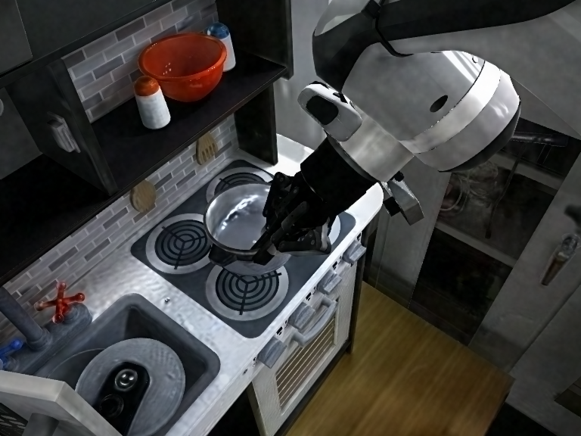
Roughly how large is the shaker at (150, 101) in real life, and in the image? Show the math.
Physical size ≈ 6.3 cm
Edges: (142, 76), (159, 128)
Apparent size = √((159 − 142)² + (128 − 76)²) = 55 px
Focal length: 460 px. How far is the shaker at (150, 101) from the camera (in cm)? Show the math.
Depth = focal length × physical size / apparent size = 460 × 6.3 / 55 = 52.7 cm
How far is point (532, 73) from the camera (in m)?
0.20
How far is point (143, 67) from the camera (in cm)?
55.6
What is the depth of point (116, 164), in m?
0.53
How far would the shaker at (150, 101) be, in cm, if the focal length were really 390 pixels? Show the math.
Depth = focal length × physical size / apparent size = 390 × 6.3 / 55 = 44.7 cm
